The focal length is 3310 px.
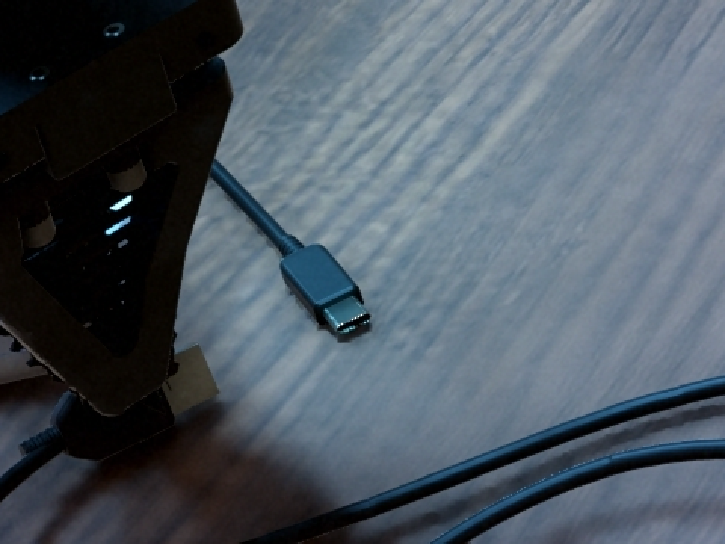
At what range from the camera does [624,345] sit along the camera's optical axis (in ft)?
2.236

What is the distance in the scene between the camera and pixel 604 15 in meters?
0.783

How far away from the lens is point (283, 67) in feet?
2.630

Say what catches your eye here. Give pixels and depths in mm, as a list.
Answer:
- small black plug [317, 283]: 715 mm
- black charger cable [378, 505]: 648 mm

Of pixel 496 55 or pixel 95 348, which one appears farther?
pixel 496 55

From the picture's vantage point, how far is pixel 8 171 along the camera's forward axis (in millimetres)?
583

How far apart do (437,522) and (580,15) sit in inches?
6.97

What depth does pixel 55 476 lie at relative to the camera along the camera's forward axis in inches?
27.38

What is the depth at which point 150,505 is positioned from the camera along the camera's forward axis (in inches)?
26.75

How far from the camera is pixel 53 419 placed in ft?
2.258

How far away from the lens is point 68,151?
1.930ft

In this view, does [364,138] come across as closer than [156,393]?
No

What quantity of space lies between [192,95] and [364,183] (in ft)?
0.452

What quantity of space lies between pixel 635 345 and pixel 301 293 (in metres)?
0.078

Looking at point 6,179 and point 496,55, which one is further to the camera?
point 496,55

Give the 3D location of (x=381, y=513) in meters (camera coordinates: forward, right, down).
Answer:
(0.649, 0.004, 0.047)

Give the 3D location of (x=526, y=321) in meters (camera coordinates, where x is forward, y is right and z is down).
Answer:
(0.696, 0.034, 0.010)

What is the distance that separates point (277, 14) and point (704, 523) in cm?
23.7
